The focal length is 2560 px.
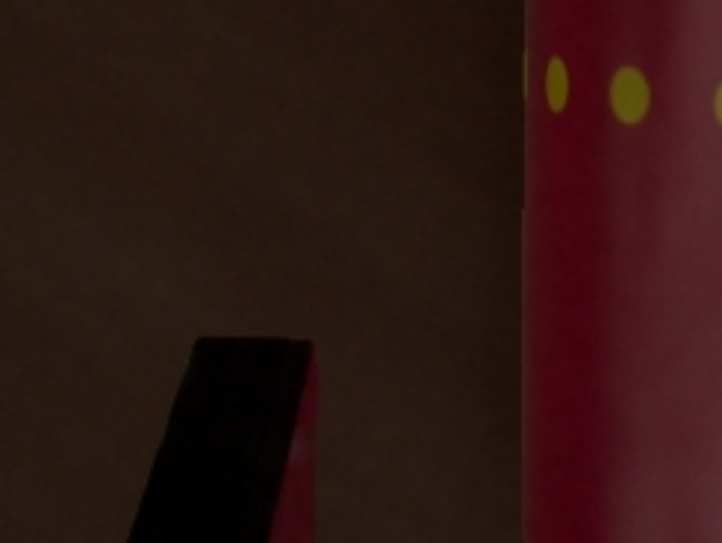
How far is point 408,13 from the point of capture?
9.70 inches

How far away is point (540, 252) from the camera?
206 millimetres

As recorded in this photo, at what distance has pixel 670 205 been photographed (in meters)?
0.190

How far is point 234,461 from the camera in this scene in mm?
140

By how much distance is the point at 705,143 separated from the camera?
187mm

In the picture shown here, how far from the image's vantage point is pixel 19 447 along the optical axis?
0.843ft

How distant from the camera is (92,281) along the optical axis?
0.254 m

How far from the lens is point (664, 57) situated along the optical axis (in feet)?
0.619

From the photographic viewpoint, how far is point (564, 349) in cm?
20.3

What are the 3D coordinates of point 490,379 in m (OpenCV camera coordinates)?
(0.013, 0.011, 0.252)
